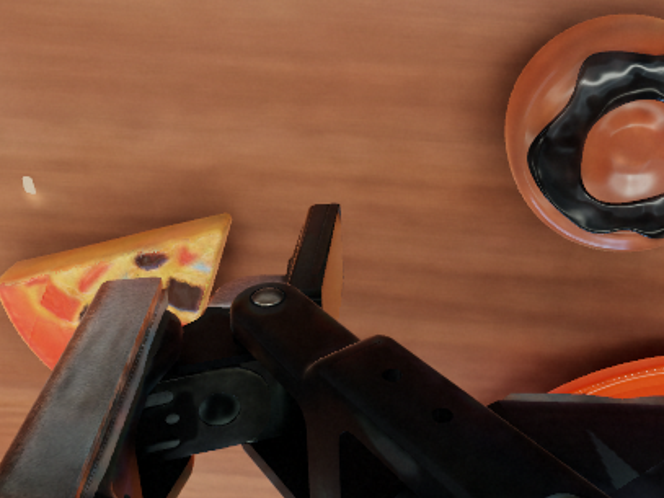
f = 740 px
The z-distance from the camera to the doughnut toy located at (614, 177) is 17.7 cm.
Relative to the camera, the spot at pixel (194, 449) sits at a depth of 11.6 cm.
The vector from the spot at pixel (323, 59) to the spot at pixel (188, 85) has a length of 3.9 cm.
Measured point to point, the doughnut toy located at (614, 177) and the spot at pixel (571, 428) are 10.3 cm apart.
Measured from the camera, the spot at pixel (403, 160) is 20.7 cm away.
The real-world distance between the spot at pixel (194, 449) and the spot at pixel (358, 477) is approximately 2.9 cm.
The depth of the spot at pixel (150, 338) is 10.5 cm.
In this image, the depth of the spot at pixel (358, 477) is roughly 9.8 cm.
